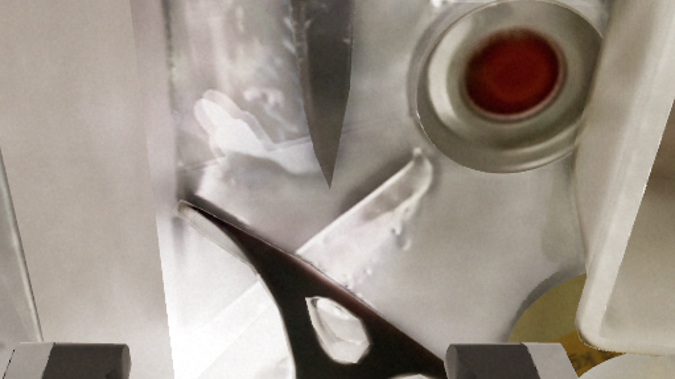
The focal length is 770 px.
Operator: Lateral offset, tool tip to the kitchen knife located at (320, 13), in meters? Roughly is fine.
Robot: right 0.03
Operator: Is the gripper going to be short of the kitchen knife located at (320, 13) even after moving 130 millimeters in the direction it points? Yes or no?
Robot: yes
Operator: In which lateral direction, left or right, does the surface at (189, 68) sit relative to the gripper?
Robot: left
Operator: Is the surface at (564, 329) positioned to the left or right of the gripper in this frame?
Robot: right
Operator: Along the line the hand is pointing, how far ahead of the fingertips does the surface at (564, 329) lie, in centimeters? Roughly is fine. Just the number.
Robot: 26
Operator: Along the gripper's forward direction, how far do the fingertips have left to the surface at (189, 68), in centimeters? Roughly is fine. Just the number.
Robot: 33
